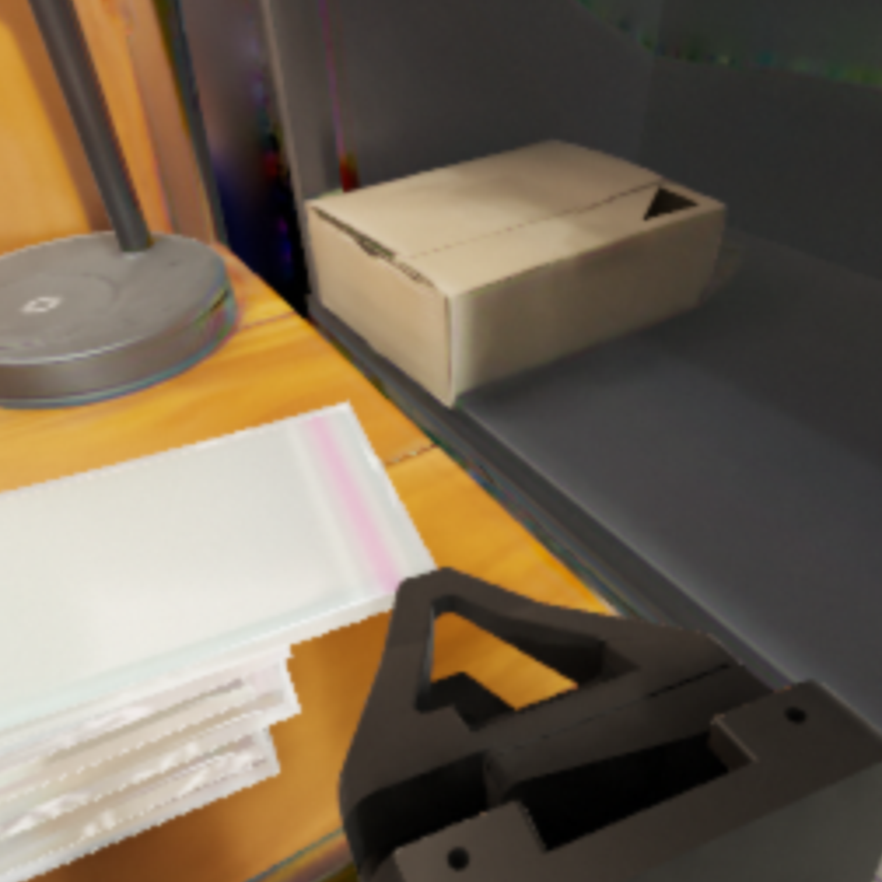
Width of the brown cardboard box located at (505, 267) please. Give it in centimeters. Just the number. -> 23.5
Measure the black lamp stand located at (15, 341) to the brown cardboard box located at (505, 267), straight line. Give it in centimeters. Just the number. -> 24.1
Estimate the camera's range to the black lamp stand. Give it in centimeters. Just the number. -> 32.0
Tell me the distance between the camera and the brown cardboard box located at (505, 267). Give it in centimeters. Just the number. -> 32.3
